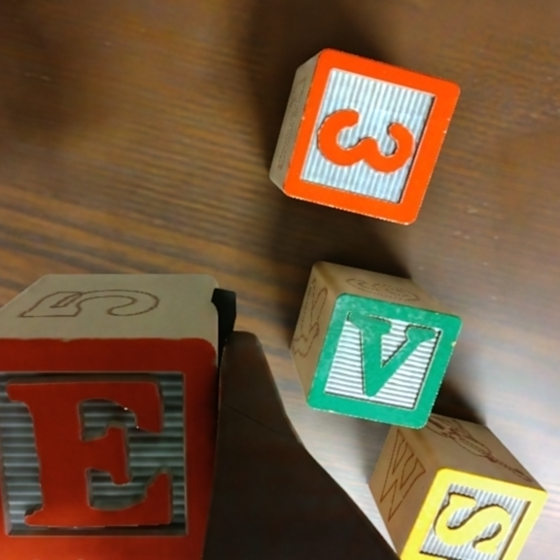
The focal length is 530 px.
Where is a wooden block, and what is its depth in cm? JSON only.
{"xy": [355, 119], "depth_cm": 10.8}
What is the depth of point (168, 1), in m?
0.13
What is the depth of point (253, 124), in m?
0.14
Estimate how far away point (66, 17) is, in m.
0.13
